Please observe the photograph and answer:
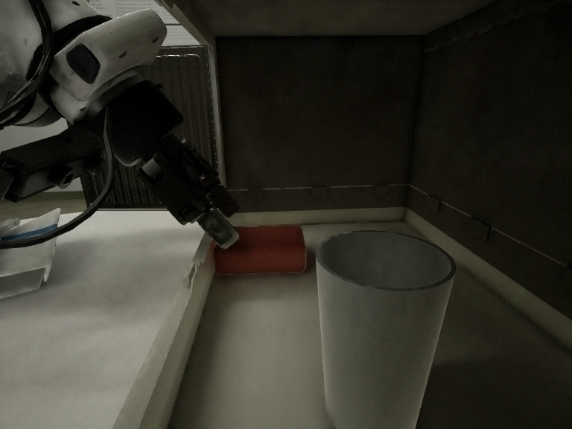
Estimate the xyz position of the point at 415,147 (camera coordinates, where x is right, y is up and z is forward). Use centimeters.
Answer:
(18.6, 9.6, 45.1)

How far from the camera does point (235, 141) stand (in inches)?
17.30

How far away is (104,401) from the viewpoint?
20.3cm

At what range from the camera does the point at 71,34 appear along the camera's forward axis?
23.8cm

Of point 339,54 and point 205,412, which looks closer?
point 205,412

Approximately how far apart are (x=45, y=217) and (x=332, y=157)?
0.400 m

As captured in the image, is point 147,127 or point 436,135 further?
point 436,135

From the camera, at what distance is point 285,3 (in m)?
0.277

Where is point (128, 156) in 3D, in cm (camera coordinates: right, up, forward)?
(-14.0, 5.2, 28.0)

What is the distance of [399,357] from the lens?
139 mm

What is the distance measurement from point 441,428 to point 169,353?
0.520ft

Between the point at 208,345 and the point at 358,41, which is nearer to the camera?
the point at 208,345

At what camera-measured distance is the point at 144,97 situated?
272mm

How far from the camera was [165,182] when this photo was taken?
0.835 ft

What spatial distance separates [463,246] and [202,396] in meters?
0.302

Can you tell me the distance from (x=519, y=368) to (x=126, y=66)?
36.2 centimetres

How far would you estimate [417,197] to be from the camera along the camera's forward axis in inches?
17.69
